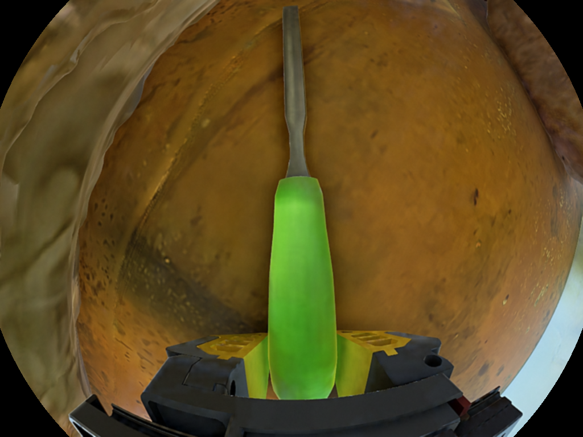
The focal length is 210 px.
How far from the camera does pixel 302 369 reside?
7.6 centimetres

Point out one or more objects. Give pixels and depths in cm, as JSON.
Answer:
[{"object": "green handled chisel", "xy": [302, 244], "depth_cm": 8.0}]

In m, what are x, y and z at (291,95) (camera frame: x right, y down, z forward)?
(0.000, -0.056, 0.087)

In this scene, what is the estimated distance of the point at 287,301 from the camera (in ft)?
0.258

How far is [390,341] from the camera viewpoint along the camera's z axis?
68 millimetres

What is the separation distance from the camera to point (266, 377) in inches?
3.34

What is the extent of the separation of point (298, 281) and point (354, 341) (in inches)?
1.35

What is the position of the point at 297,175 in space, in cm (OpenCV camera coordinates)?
(0.2, -1.7, 8.6)

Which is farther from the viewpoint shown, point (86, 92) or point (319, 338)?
point (319, 338)

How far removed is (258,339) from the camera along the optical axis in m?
0.084

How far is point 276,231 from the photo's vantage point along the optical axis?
3.34 inches

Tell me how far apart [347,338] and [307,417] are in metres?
0.060

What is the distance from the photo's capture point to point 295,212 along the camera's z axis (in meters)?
0.081

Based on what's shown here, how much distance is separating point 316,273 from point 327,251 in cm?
1.0

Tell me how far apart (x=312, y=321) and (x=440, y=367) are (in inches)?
2.00

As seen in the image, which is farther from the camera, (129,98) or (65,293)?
(129,98)

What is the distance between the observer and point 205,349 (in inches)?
2.25

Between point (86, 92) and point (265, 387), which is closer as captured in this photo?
point (86, 92)
